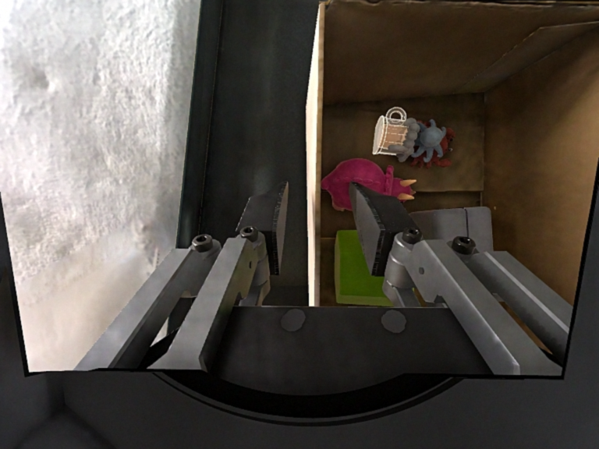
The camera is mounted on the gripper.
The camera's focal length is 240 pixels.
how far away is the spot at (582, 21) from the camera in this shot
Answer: Approx. 4.7 inches
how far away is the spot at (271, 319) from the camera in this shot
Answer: Approx. 1.9 inches
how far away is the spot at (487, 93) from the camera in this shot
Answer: Approx. 7.5 inches
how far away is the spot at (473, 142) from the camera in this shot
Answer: Approx. 7.5 inches
